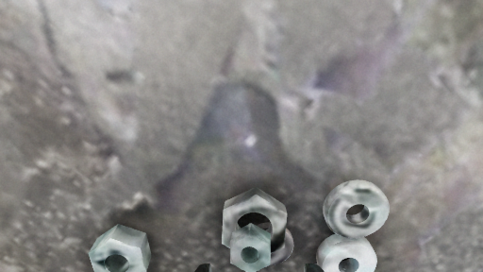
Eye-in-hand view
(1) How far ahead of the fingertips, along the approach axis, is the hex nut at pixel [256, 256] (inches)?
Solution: about 0.4 inches
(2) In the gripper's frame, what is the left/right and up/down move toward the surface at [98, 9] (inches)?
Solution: left: 1.8 inches and up: 3.0 inches
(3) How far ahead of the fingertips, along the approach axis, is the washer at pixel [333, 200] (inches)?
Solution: about 0.9 inches
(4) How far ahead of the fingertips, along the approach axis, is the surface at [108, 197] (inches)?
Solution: about 1.1 inches
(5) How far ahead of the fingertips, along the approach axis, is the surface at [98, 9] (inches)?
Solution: about 1.1 inches
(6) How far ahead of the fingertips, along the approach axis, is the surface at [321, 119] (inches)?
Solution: about 1.1 inches
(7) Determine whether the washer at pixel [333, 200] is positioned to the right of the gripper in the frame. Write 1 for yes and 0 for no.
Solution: 1
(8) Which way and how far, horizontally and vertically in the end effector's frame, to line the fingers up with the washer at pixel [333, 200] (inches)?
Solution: right: 1.1 inches and up: 0.5 inches
